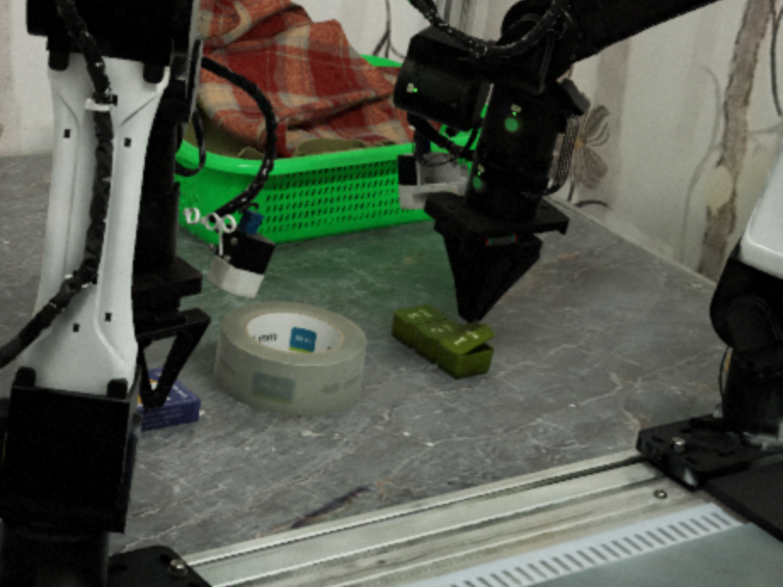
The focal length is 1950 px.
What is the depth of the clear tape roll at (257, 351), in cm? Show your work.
Actual size ≈ 11.2 cm
Edges: (218, 348), (362, 369)
Size in pixels = √((362 - 218)² + (369 - 348)²) = 146 px
Depth = focal length · actual size / size in pixels = 1950 · 11.2 / 146 = 149.6 cm
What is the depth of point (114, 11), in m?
1.059
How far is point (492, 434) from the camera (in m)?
1.497
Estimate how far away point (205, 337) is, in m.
1.587
